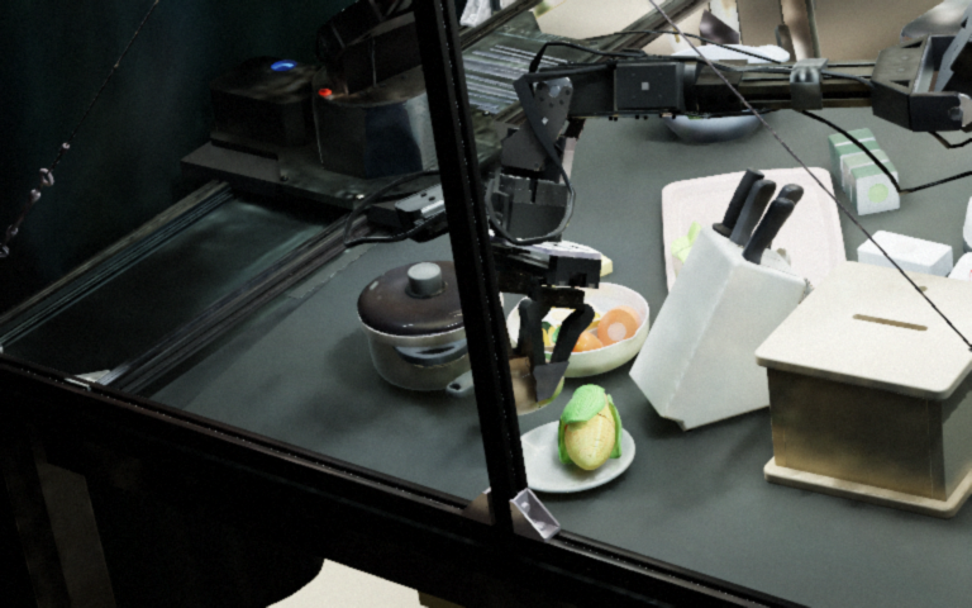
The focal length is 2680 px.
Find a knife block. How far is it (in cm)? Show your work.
Location: (718, 294)
Edge pixels: (680, 426), (760, 264)
Size in pixels = √((760 − 680)² + (426 − 264)²) = 181 px
True size ≈ 14.0 cm
Depth = focal length × true size / size in pixels = 2680 × 14.0 / 181 = 207.3 cm
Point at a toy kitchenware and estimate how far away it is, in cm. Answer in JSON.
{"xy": [754, 252], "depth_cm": 200.3}
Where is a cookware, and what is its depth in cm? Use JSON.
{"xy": [403, 300], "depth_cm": 215.4}
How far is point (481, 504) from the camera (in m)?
1.938
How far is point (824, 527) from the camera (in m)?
1.921
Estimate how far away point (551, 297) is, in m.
1.969
